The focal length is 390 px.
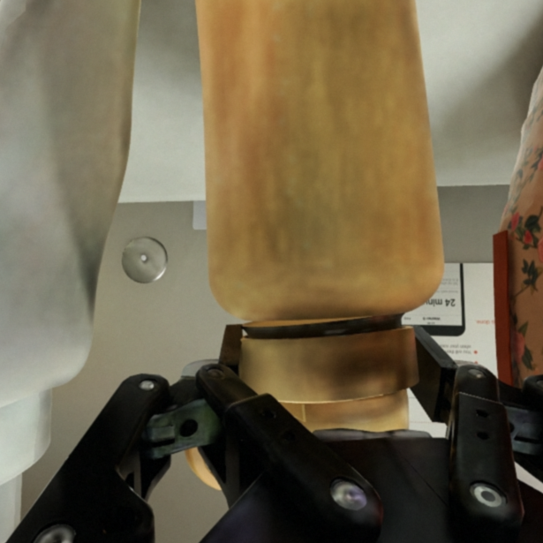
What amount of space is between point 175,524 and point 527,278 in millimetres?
843

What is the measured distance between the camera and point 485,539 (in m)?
0.067

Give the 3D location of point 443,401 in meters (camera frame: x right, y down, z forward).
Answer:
(0.058, 0.044, 0.131)

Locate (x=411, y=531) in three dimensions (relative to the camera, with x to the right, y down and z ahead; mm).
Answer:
(25, 47, 70)

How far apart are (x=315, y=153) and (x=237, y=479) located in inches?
3.62

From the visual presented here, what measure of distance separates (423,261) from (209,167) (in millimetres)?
82

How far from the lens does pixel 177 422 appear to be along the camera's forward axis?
0.110 m

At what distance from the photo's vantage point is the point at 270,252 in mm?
118

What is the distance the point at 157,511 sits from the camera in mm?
830

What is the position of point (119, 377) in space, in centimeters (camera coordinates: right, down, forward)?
(-33.9, 23.7, 87.1)

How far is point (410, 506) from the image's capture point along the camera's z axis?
75 millimetres

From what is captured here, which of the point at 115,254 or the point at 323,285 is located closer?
the point at 323,285

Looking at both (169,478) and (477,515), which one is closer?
(477,515)

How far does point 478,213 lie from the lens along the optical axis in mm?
811

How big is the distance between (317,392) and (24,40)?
11.6 cm

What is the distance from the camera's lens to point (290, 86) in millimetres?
121

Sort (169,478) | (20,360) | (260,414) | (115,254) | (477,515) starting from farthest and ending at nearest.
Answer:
(115,254) > (169,478) > (20,360) > (260,414) > (477,515)

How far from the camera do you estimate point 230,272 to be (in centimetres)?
12.9

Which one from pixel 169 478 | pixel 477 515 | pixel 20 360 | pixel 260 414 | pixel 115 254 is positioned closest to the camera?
pixel 477 515

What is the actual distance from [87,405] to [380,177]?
0.937m

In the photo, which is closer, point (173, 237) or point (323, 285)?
point (323, 285)

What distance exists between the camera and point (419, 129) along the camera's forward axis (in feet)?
0.426

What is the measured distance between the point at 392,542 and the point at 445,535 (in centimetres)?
1.0
